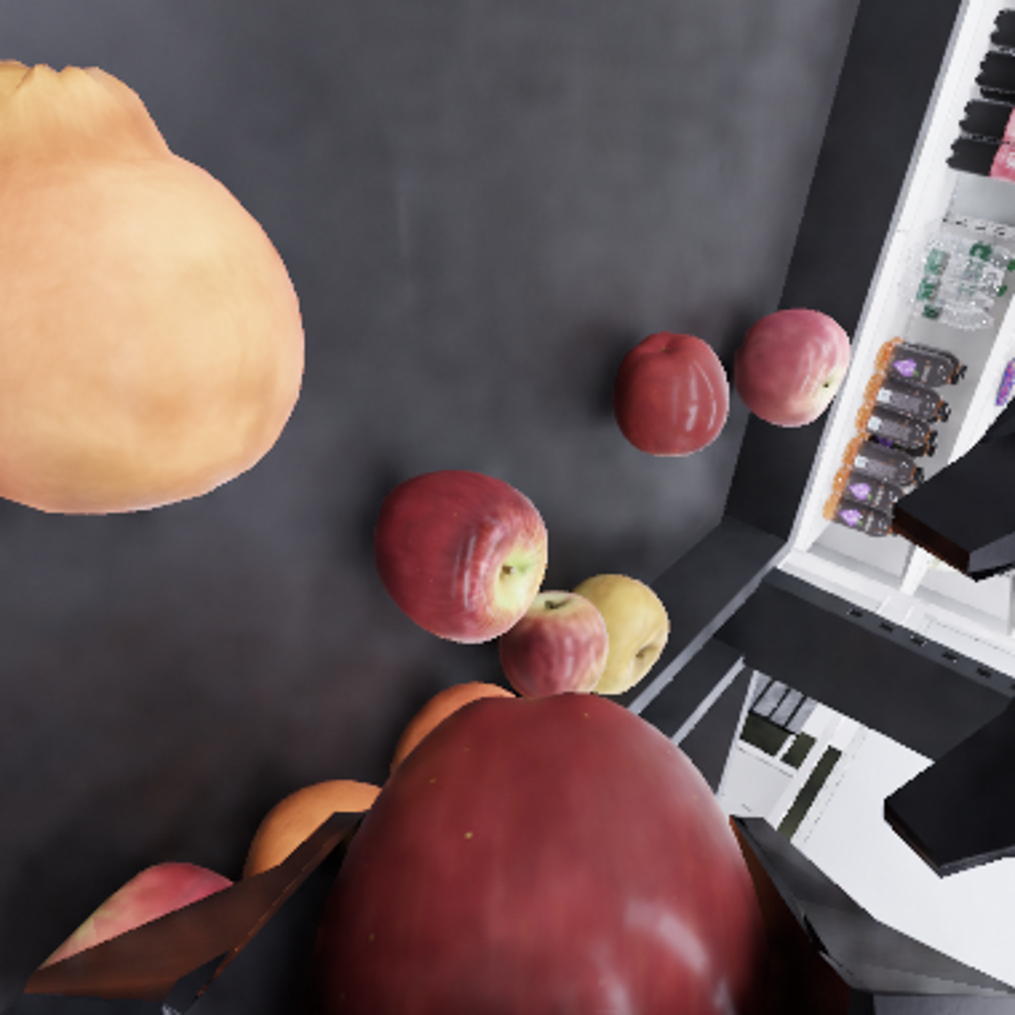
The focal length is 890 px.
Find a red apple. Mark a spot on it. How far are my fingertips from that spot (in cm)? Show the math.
Where the fingertips would meet: pixel (547, 862), depth: about 16.9 cm
Red apple: pixel (797, 343), depth: about 69.4 cm
Forward = object depth - fingertip depth = 69.4 - 16.9 = 52.5 cm
Right of the fingertips: about 18.1 cm
Down from the fingertips: about -22.1 cm
Total distance = sqrt(forward^2 + right^2 + down^2) = sqrt(52.5^2 + 18.1^2 + (-22.1)^2) = 59.8 cm
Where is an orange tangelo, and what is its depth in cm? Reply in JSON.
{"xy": [172, 351], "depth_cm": 19.4}
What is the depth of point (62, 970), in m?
0.105
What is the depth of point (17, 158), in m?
0.187
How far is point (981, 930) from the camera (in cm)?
141.5
